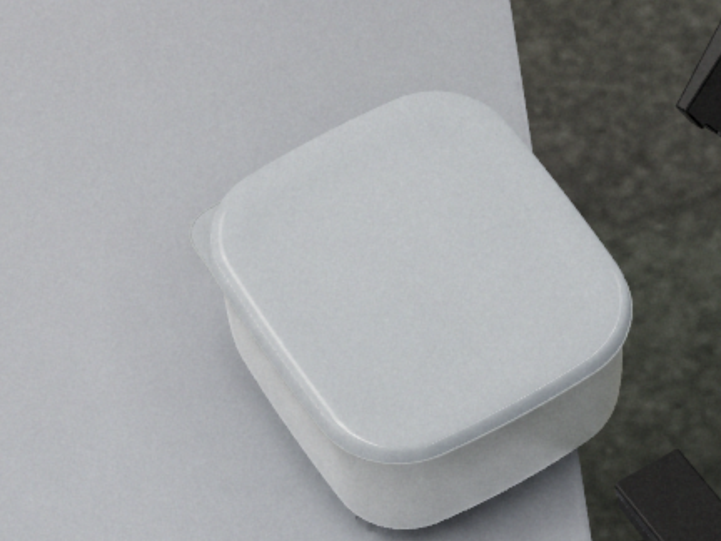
### If you measured from the camera, would the spot at x=716, y=182 or the spot at x=720, y=94 be closer?
Of the two, the spot at x=716, y=182 and the spot at x=720, y=94, the one nearest the camera is the spot at x=720, y=94.

### Depth check: which is nearer the camera, the spot at x=701, y=20 or the white snap-on lid at x=403, y=226?
Between the spot at x=701, y=20 and the white snap-on lid at x=403, y=226, the one more in the foreground is the white snap-on lid at x=403, y=226.

### Of the spot at x=641, y=366 and the spot at x=513, y=156, is the latter farther from the camera?
No

### How much distance separates the camera from the spot at x=581, y=458?
From the viewpoint of this photo, the spot at x=581, y=458 is 7.0 feet away.

### How far are the white snap-on lid at x=403, y=226 and the spot at x=641, y=366 from each other?
The segment joining the white snap-on lid at x=403, y=226 and the spot at x=641, y=366 has a length of 2.6 feet.

